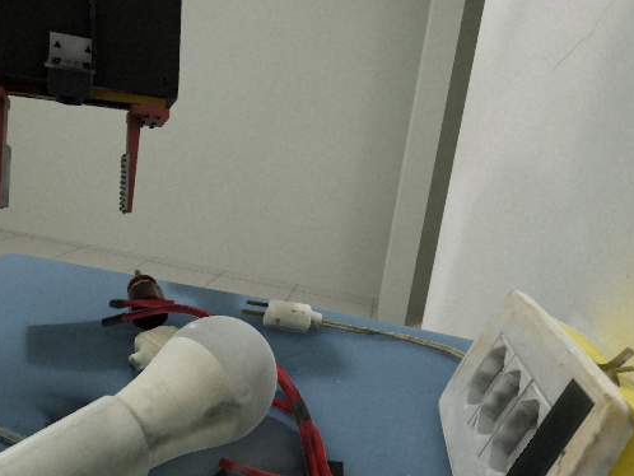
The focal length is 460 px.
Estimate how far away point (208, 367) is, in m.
0.197
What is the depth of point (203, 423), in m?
0.191
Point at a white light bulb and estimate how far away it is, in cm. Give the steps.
Location: (211, 406)
Edges: (136, 419), (272, 352)
Apparent size = √((272 - 136)² + (419 - 352)²) = 152 px
Actual size ≈ 6.5 cm
Distance from the camera = focal length × actual size / apparent size = 460 × 6.5 / 152 = 19.7 cm
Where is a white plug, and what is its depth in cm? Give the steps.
Location: (274, 317)
Edges: (241, 309), (320, 320)
Apparent size = √((320 - 241)² + (320 - 309)²) = 80 px
Actual size ≈ 6.1 cm
Distance from the camera = focal length × actual size / apparent size = 460 × 6.1 / 80 = 35.1 cm
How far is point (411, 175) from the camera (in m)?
2.169
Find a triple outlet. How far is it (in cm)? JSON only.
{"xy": [576, 439], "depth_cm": 15.5}
